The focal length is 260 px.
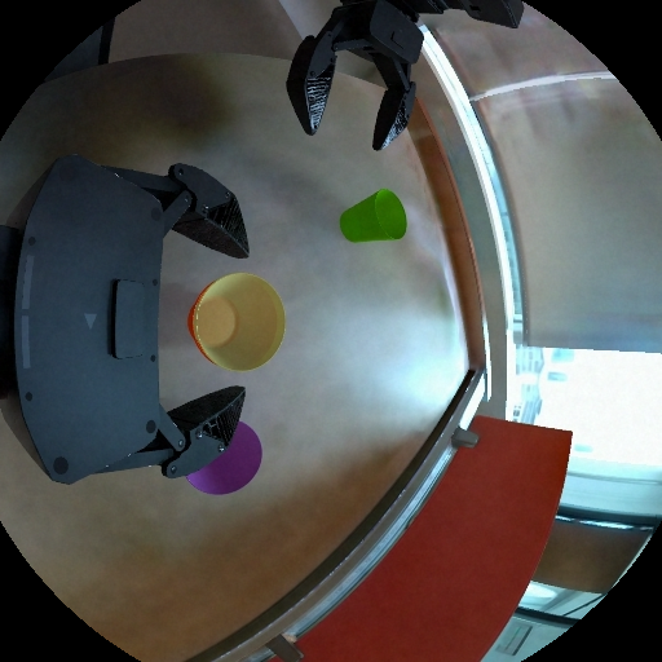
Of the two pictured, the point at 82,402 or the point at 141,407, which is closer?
the point at 82,402

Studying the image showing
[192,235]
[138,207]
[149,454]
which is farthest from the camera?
[192,235]

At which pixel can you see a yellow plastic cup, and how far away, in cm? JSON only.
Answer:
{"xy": [242, 343], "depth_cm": 25.8}

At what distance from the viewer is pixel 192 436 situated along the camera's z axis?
10.5 centimetres

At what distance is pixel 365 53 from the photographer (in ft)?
0.507

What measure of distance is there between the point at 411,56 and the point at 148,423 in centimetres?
33.4

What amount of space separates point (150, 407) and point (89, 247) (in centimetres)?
5.1

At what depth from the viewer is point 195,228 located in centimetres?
12.0

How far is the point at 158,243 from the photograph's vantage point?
0.068 metres

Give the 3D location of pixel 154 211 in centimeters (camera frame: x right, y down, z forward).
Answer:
(-5.5, -3.7, 6.3)

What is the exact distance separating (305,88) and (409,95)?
0.457 feet

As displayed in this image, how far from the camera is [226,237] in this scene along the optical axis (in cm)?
13.7

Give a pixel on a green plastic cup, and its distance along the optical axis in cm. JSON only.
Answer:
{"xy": [380, 217], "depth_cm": 39.9}

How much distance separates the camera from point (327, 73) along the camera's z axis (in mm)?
141

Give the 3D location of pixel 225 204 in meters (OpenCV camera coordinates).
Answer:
(-0.058, -0.070, 0.126)

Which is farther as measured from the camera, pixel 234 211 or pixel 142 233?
pixel 234 211

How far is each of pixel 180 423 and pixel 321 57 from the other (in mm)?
265

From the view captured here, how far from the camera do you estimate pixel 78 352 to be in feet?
0.136

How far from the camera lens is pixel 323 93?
0.151 meters
